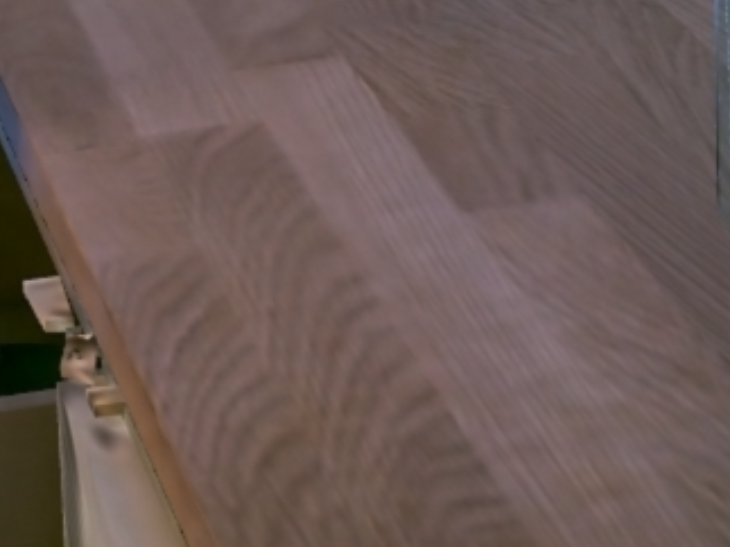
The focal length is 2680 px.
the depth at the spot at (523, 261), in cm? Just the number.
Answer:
98.2
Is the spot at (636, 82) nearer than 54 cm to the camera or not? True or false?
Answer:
false
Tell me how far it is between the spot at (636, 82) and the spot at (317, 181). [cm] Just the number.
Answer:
16.0
